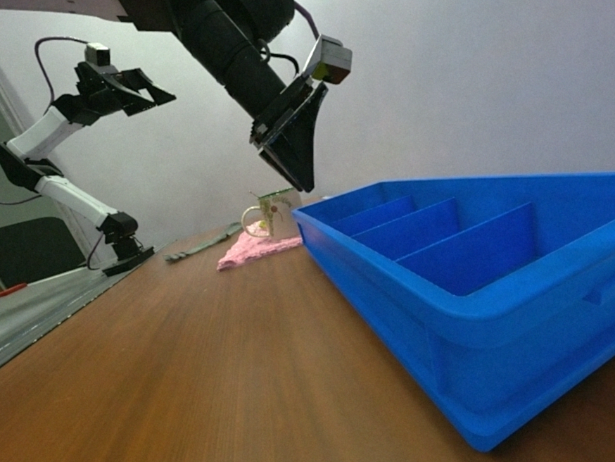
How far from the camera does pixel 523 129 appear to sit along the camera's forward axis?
0.25 m

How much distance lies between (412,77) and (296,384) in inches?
19.16

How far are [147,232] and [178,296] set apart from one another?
2.718 ft

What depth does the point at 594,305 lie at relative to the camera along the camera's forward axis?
0.10 m

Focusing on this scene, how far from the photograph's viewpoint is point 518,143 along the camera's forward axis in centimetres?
25.7

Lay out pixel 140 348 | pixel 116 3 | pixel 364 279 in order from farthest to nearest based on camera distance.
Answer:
pixel 140 348, pixel 116 3, pixel 364 279

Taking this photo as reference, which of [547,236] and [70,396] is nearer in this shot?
[547,236]

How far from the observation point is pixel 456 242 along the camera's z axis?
17.9 centimetres

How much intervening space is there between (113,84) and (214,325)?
677 mm

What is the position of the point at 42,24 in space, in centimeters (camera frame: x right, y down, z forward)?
(-97.1, -76.7, 82.8)

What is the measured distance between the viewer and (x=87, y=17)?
0.85 meters

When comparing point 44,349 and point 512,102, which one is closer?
point 512,102

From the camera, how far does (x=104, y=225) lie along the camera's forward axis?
28.34 inches

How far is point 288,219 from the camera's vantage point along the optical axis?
49.4cm

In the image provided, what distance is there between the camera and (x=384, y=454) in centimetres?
11.6

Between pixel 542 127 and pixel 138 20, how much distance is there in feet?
1.50

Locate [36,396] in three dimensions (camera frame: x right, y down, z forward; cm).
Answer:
(-28.8, 17.6, 25.8)
